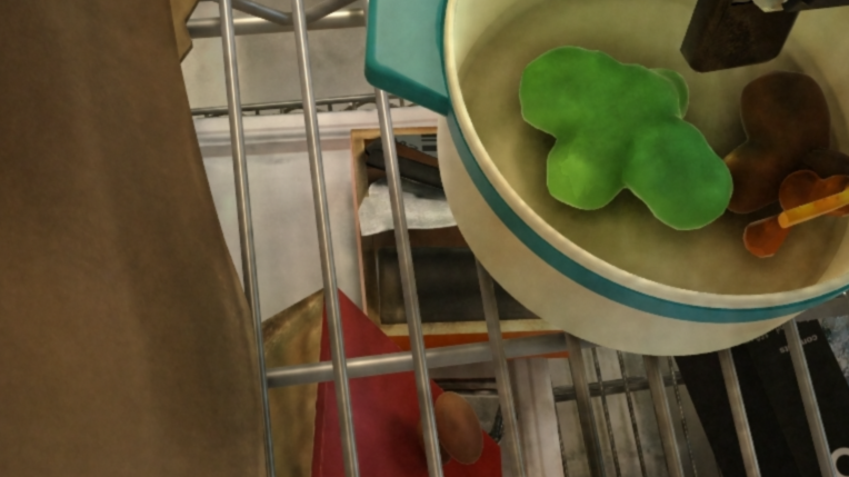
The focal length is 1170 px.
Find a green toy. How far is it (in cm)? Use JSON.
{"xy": [561, 99], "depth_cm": 29.6}
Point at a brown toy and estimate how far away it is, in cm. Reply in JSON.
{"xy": [783, 166], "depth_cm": 30.6}
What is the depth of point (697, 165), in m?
0.288
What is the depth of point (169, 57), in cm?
30.9
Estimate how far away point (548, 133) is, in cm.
32.0
